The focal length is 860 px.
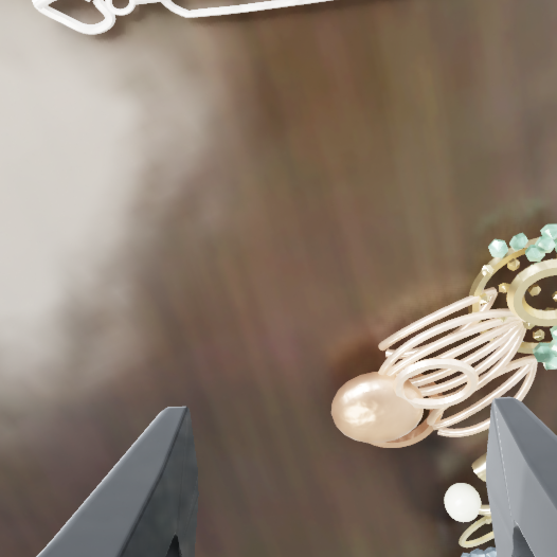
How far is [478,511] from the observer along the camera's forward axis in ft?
0.597

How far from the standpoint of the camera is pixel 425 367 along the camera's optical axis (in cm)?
15.7

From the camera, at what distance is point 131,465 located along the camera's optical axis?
0.305 feet

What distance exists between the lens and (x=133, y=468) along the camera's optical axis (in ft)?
0.303

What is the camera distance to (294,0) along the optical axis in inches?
5.02

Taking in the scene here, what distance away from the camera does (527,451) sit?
3.59 inches

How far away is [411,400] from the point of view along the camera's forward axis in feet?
0.532

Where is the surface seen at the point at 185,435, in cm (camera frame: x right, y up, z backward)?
(-1.1, -1.8, -10.6)

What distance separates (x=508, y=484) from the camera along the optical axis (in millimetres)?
99
